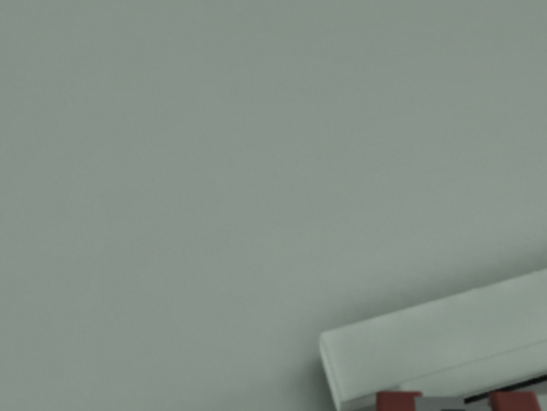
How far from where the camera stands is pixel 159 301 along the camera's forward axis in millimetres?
143

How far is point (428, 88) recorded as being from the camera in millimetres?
150

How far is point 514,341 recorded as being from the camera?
0.133 m

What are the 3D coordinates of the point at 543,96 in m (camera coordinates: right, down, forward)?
(0.027, -0.011, 0.149)

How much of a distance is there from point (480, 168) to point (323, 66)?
0.063ft

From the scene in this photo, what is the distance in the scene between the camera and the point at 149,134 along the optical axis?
0.149 metres

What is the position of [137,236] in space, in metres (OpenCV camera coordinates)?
(-0.013, 0.003, 0.146)

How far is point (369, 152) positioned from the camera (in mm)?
148

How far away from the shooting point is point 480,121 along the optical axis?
0.488ft

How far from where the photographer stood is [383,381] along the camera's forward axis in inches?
5.21

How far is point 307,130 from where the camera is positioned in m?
0.149

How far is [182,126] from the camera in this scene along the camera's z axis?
15.0 centimetres

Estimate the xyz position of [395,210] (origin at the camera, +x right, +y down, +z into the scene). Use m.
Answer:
(0.012, 0.001, 0.146)
